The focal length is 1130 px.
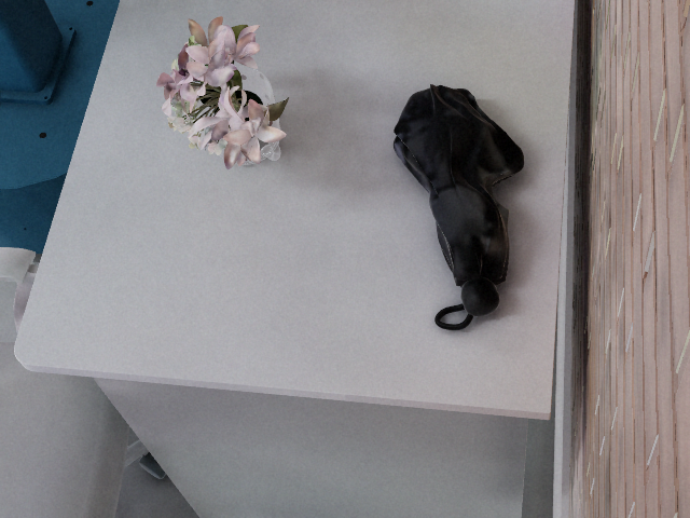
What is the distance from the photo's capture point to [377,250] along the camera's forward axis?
51.17 inches

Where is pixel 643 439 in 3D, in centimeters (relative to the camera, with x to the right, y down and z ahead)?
(17.3, 10.5, 65.8)

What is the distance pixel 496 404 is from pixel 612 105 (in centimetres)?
34.9

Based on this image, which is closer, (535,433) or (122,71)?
(122,71)

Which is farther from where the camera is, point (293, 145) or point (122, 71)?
point (122, 71)

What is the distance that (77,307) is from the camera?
1.31 meters

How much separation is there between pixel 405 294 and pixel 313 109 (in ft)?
0.94

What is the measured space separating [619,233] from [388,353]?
40.5 centimetres

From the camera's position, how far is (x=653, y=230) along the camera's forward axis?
0.65 metres

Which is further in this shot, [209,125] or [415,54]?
[415,54]

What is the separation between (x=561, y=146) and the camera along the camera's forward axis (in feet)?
4.40

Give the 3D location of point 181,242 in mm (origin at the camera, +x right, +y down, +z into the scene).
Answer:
(-193, -20, 1336)

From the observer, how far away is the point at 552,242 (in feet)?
4.20

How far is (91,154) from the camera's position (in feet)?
4.64

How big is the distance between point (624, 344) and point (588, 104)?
0.70 metres

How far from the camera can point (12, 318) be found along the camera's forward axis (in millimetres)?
2174

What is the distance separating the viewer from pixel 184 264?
1320 mm
